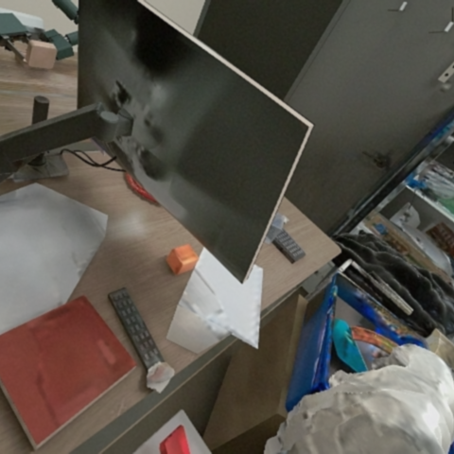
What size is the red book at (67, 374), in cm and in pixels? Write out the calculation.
Real size ≈ 18.2 cm
Edges: (36, 317), (86, 408)
Size in the image = √((86 − 36)² + (408 − 317)²) = 104 px
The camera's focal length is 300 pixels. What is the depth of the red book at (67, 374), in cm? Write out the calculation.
Depth = focal length × real size / size in the image = 300 × 18.2 / 104 = 52.5 cm
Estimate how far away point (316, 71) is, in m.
2.27
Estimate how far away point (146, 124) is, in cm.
58.3
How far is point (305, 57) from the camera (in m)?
2.28
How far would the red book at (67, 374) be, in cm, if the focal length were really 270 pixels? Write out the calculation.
Depth = focal length × real size / size in the image = 270 × 18.2 / 104 = 47.2 cm
